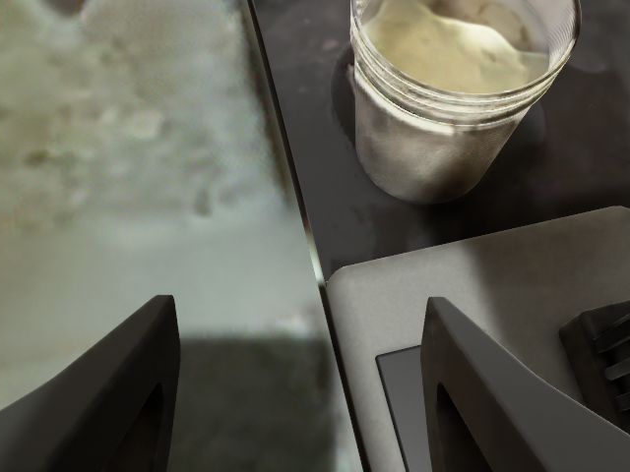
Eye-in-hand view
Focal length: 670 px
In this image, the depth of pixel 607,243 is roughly 36.0 in.
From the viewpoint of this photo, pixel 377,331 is 34.0 in away.
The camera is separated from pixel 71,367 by 3.3 in.
